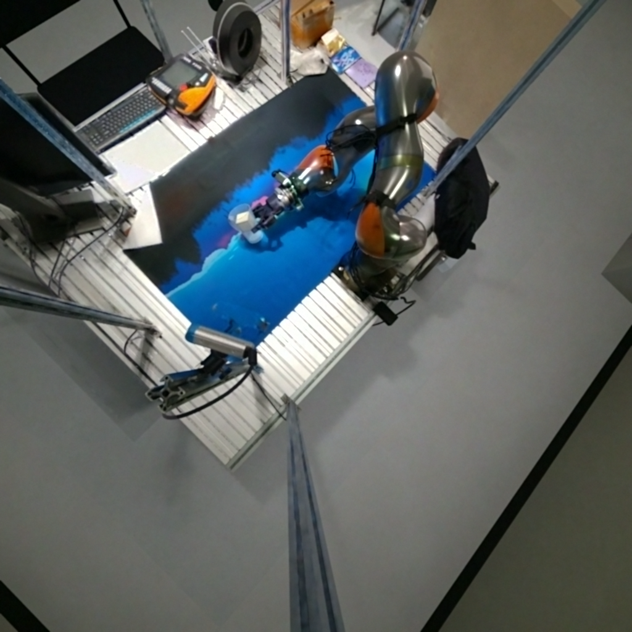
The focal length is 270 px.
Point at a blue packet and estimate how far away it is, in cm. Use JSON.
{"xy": [343, 63], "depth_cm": 131.3}
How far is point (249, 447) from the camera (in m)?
1.06
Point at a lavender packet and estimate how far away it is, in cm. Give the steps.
Position in the image: (362, 70)
Edges: (354, 63), (372, 80)
Apparent size = sqrt((372 - 354)**2 + (80 - 63)**2) = 25 px
Actual size ~ 12.4 cm
Distance from the camera = focal length * actual size / apparent size = 270 * 12.4 / 25 = 133.9 cm
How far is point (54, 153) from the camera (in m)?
0.83
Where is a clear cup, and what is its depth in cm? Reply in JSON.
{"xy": [247, 223], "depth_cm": 100.1}
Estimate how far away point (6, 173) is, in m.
0.85
